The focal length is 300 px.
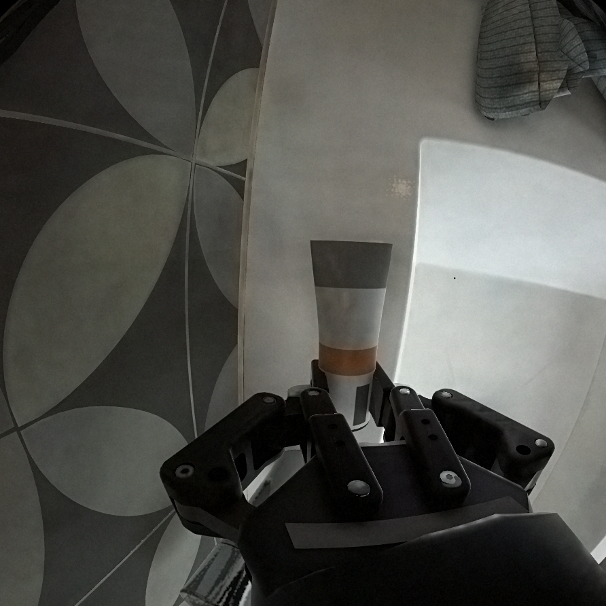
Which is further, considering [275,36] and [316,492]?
[275,36]

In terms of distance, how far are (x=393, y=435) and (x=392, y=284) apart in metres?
0.102

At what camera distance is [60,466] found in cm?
8.4

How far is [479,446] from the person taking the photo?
0.096 meters

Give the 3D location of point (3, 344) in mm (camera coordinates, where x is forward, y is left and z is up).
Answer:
(65, 104, -12)

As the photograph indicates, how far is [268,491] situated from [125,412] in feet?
0.395

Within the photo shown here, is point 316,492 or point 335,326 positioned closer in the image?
point 316,492

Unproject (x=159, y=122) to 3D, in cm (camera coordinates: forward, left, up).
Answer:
(11.9, 7.2, 9.2)

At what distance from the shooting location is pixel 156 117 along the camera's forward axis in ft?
0.380

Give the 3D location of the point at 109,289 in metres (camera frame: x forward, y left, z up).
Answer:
(0.112, 0.086, 0.007)

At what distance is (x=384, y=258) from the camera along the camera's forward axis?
139mm

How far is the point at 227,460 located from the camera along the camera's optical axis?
0.074 m

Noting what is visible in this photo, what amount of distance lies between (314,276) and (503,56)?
195 millimetres

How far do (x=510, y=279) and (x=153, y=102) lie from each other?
1.104 feet

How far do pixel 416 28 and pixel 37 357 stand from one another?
30.3 centimetres

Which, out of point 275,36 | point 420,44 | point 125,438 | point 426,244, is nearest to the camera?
point 125,438

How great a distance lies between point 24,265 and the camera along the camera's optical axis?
0.072 meters

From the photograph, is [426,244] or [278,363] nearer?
[278,363]

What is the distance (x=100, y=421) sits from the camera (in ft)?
0.357

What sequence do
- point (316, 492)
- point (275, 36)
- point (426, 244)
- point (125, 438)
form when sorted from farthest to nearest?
1. point (426, 244)
2. point (275, 36)
3. point (125, 438)
4. point (316, 492)

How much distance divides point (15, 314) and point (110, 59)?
11.1 centimetres

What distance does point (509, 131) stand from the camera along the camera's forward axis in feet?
0.471

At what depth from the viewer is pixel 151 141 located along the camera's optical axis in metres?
0.118
